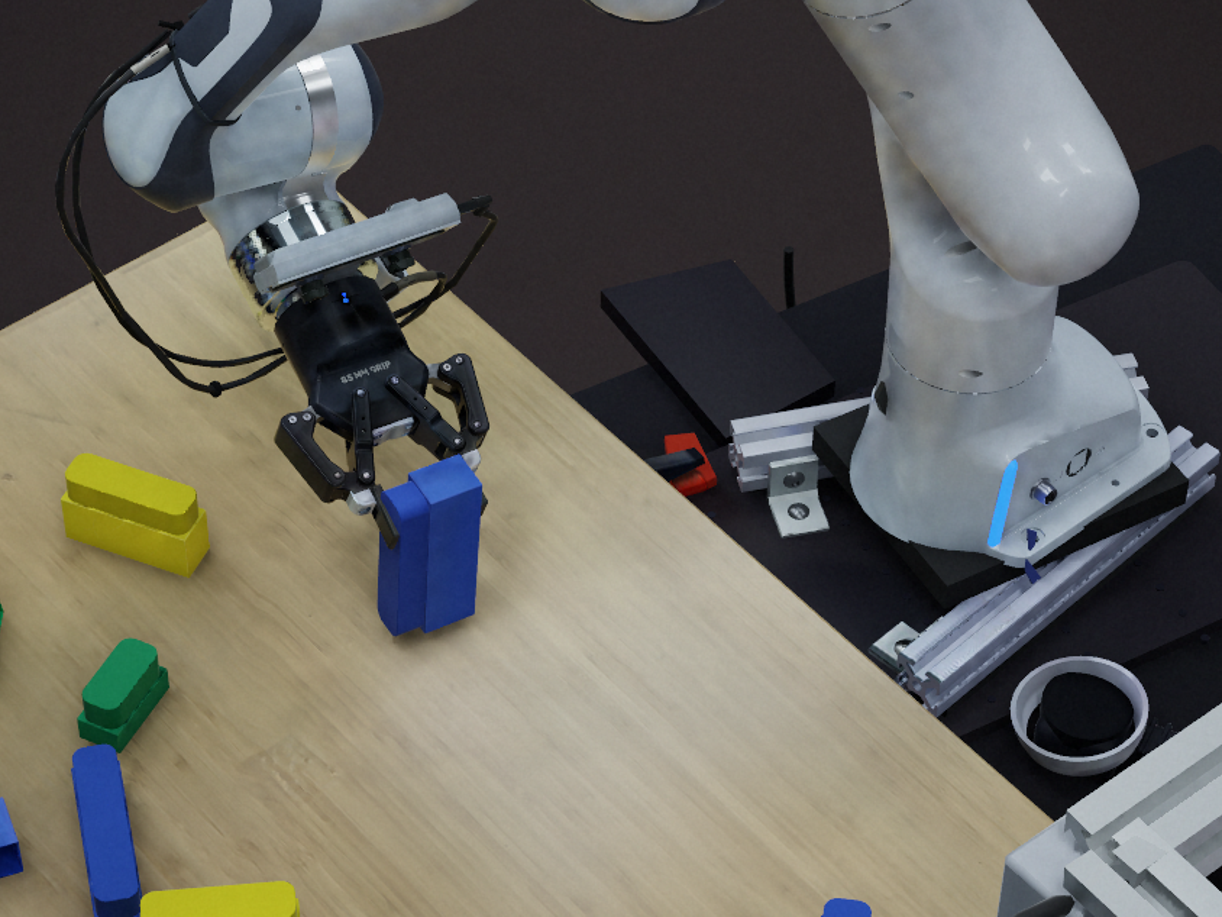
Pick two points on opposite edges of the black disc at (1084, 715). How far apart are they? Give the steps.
Real size ≈ 9.2 cm
Edge pixels: (1029, 754), (1137, 679)
Apparent size = √((1137 - 1029)² + (754 - 679)²) = 131 px
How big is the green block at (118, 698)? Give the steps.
Real size ≈ 7.3 cm
Edge pixels: (87, 740), (156, 649)
Apparent size = √((156 - 87)² + (740 - 649)²) = 114 px
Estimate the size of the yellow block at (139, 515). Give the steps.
Real size ≈ 10.0 cm
Edge pixels: (66, 491), (208, 538)
Apparent size = √((208 - 66)² + (538 - 491)²) = 150 px
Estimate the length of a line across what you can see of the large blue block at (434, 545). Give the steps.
Real size ≈ 6.5 cm
Edge pixels: (379, 543), (479, 547)
Apparent size = √((479 - 379)² + (547 - 543)²) = 100 px
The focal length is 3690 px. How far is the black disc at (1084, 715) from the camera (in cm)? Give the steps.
Distance from the camera = focal length · real size / apparent size = 3690 · 9.2 / 131 = 259.1 cm
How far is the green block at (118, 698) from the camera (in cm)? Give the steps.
Distance from the camera = focal length · real size / apparent size = 3690 · 7.3 / 114 = 236.3 cm
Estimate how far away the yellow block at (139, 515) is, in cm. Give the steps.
Distance from the camera = focal length · real size / apparent size = 3690 · 10.0 / 150 = 246.0 cm
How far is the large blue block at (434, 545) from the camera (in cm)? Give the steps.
Distance from the camera = focal length · real size / apparent size = 3690 · 6.5 / 100 = 239.8 cm
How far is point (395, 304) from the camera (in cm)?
266.1
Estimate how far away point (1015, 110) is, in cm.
219.2
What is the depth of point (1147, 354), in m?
2.73
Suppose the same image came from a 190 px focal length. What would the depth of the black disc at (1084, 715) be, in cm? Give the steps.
Distance from the camera = focal length · real size / apparent size = 190 · 9.2 / 131 = 13.3 cm
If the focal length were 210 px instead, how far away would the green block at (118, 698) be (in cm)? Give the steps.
Distance from the camera = focal length · real size / apparent size = 210 · 7.3 / 114 = 13.4 cm
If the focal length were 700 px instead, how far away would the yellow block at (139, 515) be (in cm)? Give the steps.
Distance from the camera = focal length · real size / apparent size = 700 · 10.0 / 150 = 46.7 cm
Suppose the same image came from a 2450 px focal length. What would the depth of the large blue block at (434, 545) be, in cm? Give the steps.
Distance from the camera = focal length · real size / apparent size = 2450 · 6.5 / 100 = 159.2 cm
